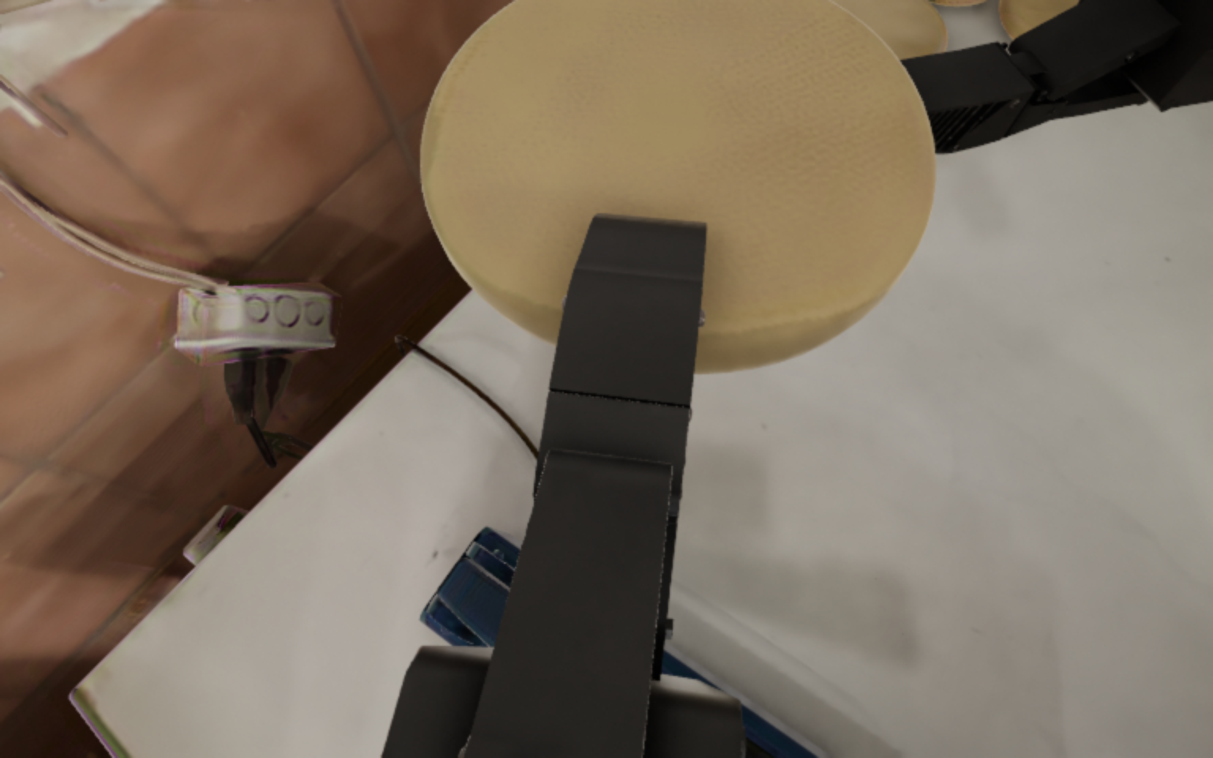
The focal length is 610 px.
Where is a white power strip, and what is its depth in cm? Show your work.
Pixel: (288, 318)
Edge pixels: (257, 285), (260, 358)
Span in the image = sqrt((260 - 257)**2 + (358 - 285)**2) = 73 px
Actual span ~ 5.9 cm
Distance from the camera = focal length * actual span / span in the image = 610 * 5.9 / 73 = 49.3 cm
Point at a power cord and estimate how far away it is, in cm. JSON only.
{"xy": [520, 431], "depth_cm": 43.6}
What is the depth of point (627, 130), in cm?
17.4
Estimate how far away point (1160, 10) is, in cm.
20.8
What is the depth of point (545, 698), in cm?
8.4
